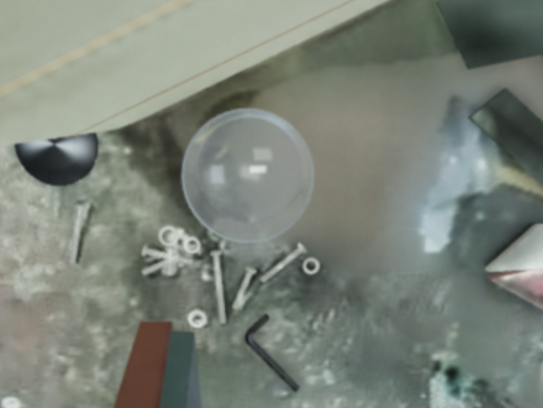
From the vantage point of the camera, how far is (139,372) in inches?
2.99

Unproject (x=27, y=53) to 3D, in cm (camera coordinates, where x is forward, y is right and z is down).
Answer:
(9.6, -3.5, -2.1)

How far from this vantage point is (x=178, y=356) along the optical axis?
0.261ft

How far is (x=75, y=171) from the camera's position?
0.369 m

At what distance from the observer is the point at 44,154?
14.44 inches

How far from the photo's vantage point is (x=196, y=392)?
8.5 cm

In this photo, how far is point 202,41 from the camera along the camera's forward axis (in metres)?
0.169

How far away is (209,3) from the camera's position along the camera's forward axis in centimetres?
12.5

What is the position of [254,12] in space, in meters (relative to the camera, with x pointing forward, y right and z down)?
(0.163, -0.004, -0.044)

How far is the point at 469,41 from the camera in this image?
0.366m
